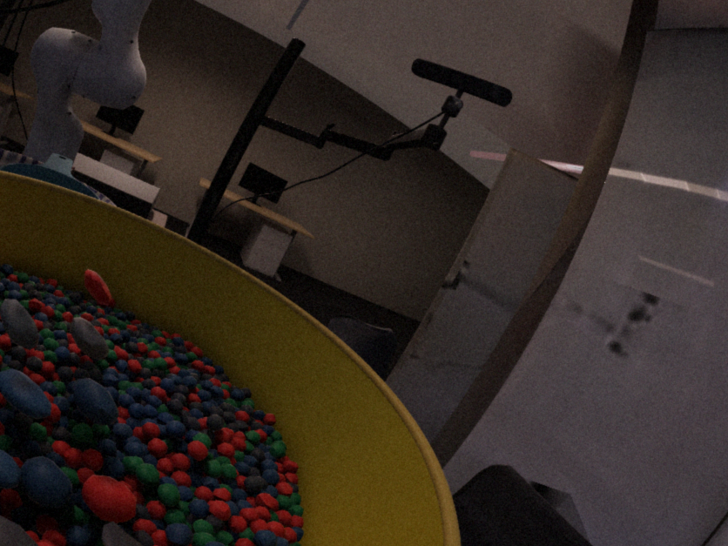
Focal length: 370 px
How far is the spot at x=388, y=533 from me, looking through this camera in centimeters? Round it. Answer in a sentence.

Its depth is about 7 cm.

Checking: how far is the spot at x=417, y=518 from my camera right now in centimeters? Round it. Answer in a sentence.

Its depth is about 7 cm.

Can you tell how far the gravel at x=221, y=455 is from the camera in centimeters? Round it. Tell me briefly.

About 9 cm.

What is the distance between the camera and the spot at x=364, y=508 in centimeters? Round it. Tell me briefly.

Roughly 8 cm from the viewpoint.

